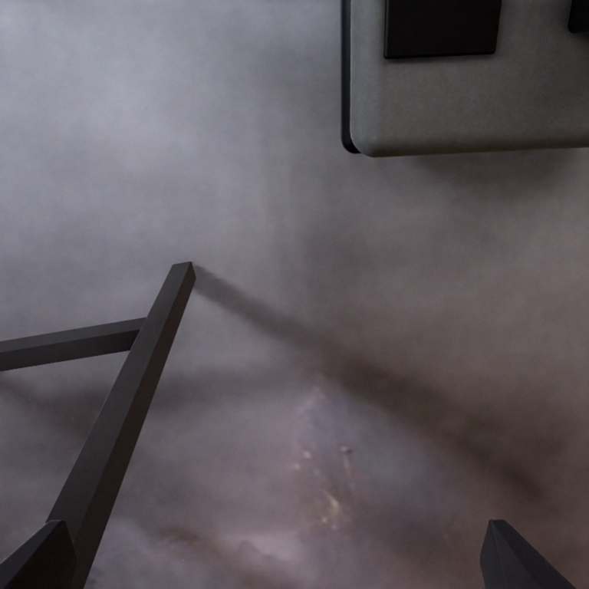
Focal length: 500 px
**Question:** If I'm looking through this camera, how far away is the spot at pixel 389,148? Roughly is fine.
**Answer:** 73 cm.

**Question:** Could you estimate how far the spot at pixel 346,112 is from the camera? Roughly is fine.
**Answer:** 79 cm.

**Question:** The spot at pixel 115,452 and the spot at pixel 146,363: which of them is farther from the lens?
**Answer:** The spot at pixel 146,363.

